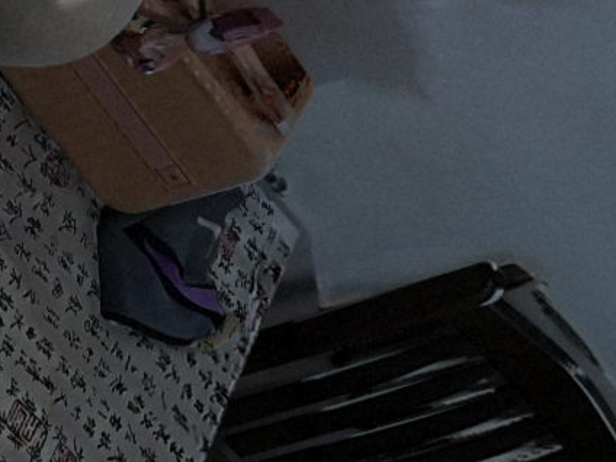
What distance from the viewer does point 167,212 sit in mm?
3634

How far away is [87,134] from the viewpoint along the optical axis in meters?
3.538

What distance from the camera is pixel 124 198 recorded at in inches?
141.11

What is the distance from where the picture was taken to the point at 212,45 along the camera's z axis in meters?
3.198

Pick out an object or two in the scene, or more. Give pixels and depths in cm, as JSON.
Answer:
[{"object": "pink flowers", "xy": [150, 48], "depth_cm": 323.9}]

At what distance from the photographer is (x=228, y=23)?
3201 millimetres

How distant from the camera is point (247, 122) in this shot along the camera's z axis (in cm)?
346.3

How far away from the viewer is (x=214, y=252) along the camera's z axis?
12.178 ft

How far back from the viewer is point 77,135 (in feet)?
11.631
